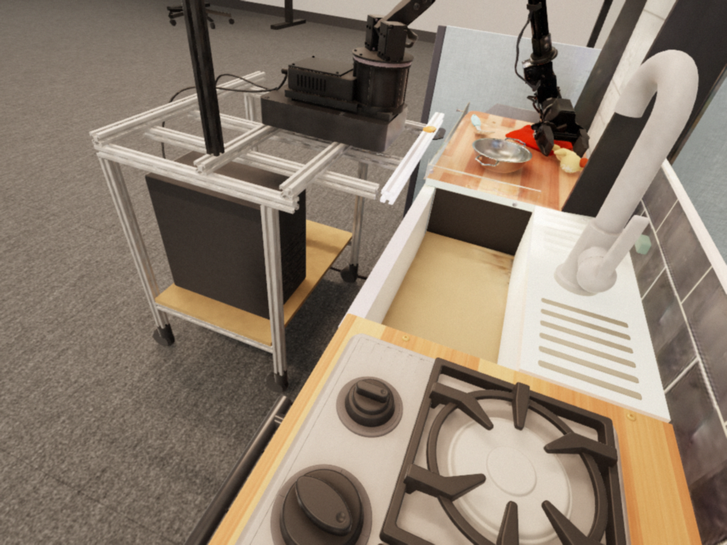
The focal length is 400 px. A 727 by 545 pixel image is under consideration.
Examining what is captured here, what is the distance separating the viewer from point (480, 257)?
0.63 m

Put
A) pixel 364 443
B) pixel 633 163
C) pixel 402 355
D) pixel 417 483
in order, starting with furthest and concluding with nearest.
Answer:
pixel 633 163
pixel 402 355
pixel 364 443
pixel 417 483

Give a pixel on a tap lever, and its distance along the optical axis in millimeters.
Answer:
(589,279), 379 millimeters

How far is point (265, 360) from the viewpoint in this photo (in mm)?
958

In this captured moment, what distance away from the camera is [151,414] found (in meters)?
0.83

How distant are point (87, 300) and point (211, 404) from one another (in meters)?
0.49

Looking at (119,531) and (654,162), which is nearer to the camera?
(654,162)

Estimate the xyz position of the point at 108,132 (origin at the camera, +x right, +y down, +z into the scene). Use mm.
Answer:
(-406, -224, 640)

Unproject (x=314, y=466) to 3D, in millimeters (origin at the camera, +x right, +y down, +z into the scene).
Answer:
(-31, 122, 252)

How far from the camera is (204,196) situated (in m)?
0.69

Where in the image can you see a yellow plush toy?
(577, 164)

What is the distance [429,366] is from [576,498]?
0.414ft

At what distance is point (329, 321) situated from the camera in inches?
42.30

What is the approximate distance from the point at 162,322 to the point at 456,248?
26.35 inches

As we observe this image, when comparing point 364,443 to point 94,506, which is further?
point 94,506

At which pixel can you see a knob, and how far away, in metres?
(323, 502), 0.218 metres

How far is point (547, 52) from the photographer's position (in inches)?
28.18

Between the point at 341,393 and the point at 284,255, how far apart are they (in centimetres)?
52.8

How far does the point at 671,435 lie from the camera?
1.011ft

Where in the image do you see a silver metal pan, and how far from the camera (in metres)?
(510,160), 0.682 metres

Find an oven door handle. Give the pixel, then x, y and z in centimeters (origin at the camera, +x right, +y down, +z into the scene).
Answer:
(275, 413), at (-7.7, 12.3, 35.1)

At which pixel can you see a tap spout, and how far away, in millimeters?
(666, 114), 324 millimeters

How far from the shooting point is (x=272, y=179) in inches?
29.25
